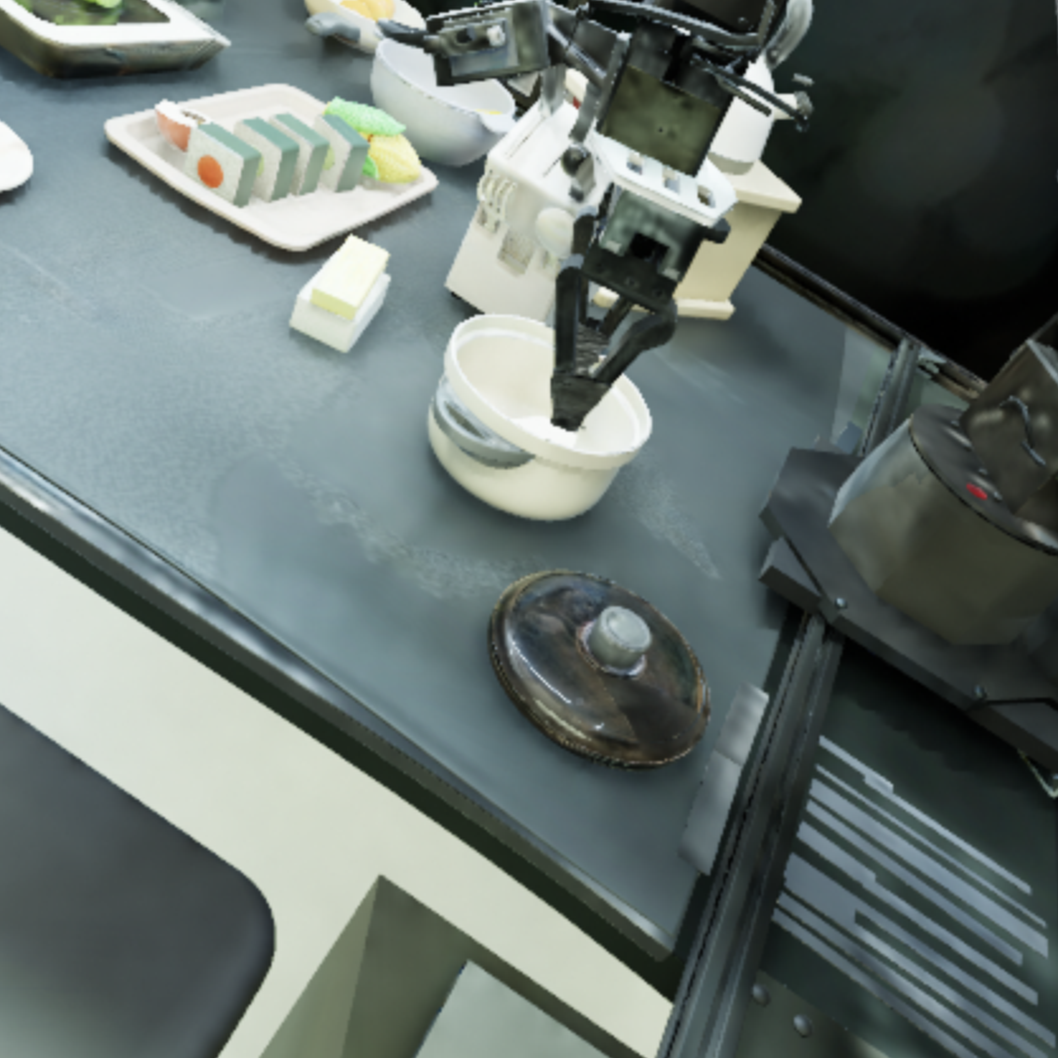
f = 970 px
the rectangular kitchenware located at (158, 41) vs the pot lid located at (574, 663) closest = the pot lid
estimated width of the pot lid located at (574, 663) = 111mm
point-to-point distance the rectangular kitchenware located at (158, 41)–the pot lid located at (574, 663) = 539mm
